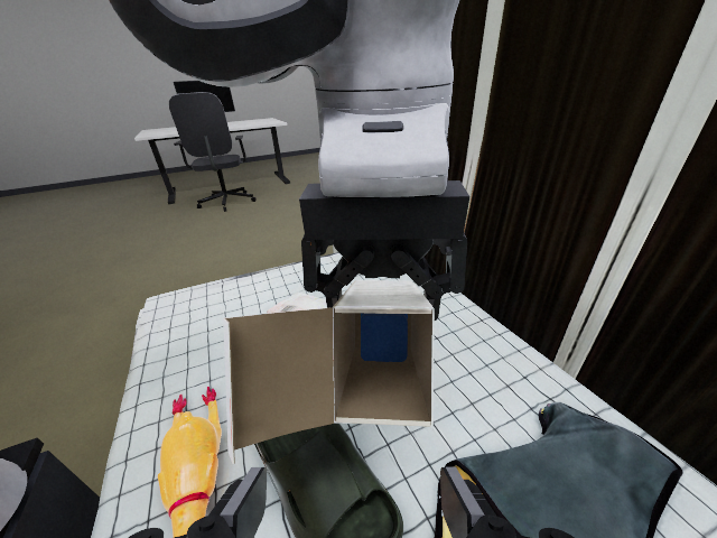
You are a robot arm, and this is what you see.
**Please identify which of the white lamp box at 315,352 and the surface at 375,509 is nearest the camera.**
white lamp box at 315,352

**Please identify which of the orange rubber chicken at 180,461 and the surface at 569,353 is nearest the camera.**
orange rubber chicken at 180,461

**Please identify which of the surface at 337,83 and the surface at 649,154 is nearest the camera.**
surface at 337,83

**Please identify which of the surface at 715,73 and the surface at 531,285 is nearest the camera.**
surface at 715,73

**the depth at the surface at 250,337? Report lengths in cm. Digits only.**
22.4

